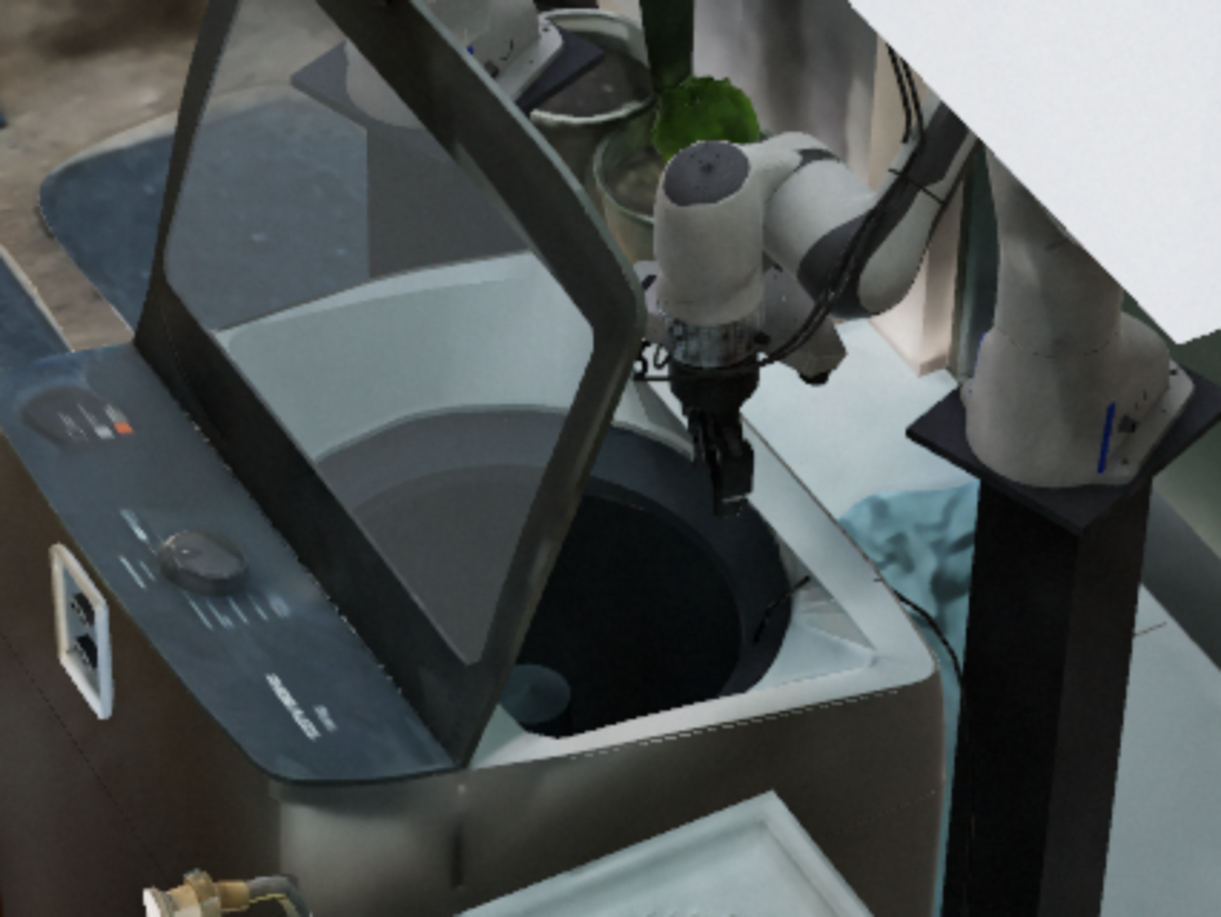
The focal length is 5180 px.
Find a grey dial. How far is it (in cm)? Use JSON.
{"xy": [196, 565], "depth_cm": 432.2}
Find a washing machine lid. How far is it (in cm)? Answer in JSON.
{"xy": [333, 353], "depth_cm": 431.6}
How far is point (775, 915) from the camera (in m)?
4.237
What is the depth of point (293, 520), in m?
4.401
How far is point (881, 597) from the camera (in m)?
4.515
